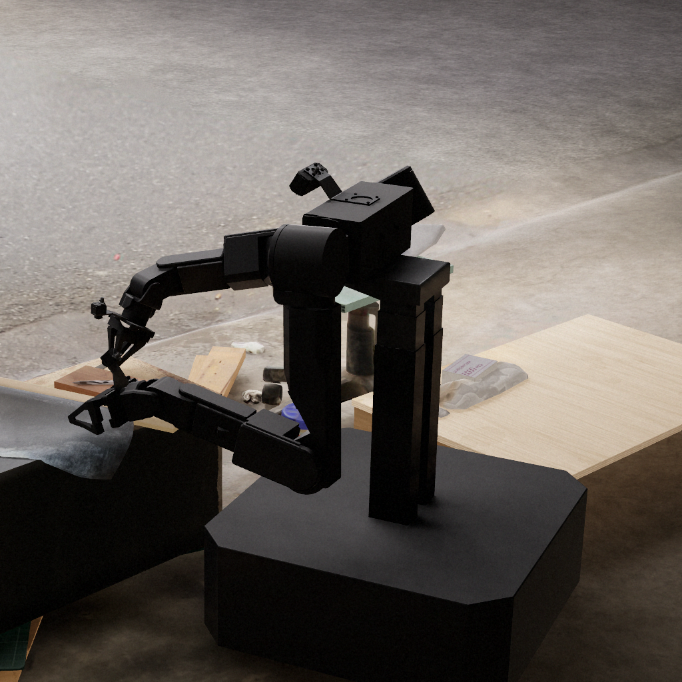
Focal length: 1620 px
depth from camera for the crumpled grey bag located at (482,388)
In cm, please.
377cm
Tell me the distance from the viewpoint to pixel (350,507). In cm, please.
311cm
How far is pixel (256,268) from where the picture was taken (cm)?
339cm
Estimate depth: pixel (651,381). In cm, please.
391cm
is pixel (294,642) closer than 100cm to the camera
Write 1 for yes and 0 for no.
0
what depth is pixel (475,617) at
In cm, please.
279cm
